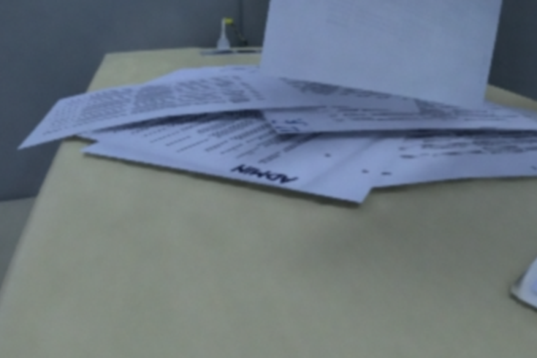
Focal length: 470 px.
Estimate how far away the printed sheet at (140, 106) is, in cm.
49.2
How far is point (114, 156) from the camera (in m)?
0.325
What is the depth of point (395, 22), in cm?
24.5
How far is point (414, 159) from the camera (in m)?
0.313
